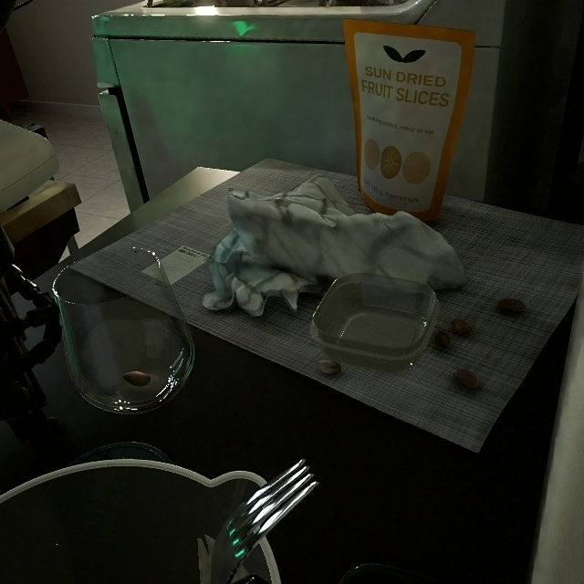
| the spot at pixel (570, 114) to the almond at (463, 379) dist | 127.6 cm |
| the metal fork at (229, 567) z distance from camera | 20.0 cm |
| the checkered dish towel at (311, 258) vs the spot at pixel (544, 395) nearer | the spot at pixel (544, 395) |
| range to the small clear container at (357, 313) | 49.9 cm |
